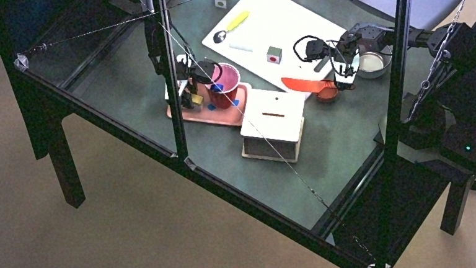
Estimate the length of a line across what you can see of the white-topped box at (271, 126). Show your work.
Real size: about 18.5 cm
Edge pixels: (268, 161), (276, 91)
Apparent size = sqrt((276 - 268)^2 + (161 - 91)^2) = 70 px
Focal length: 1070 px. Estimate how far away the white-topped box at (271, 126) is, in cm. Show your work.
Depth = focal length * real size / apparent size = 1070 * 18.5 / 70 = 282.8 cm
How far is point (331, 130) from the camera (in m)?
2.90
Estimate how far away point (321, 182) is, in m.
2.81
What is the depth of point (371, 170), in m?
2.80
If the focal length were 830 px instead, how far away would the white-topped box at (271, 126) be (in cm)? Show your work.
Depth = focal length * real size / apparent size = 830 * 18.5 / 70 = 219.4 cm
